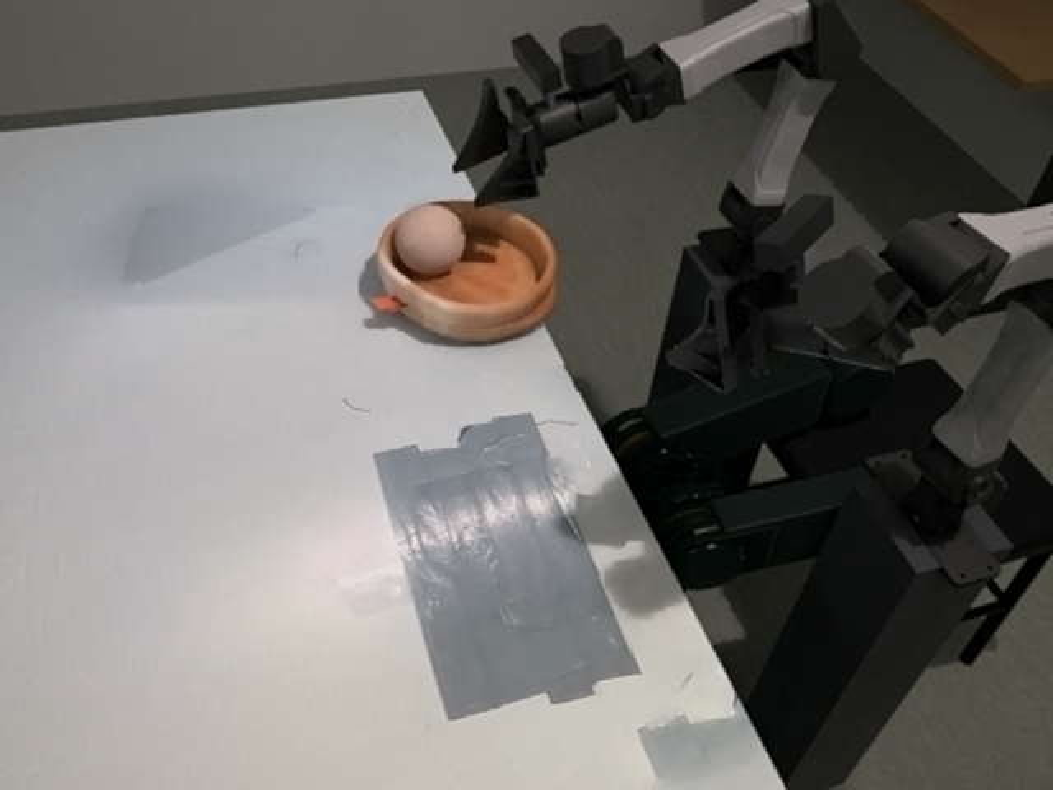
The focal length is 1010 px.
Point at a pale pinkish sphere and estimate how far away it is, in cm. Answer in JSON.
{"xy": [420, 246], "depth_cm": 124.9}
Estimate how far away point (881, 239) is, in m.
2.827
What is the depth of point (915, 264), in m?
0.810
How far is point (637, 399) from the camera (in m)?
2.308
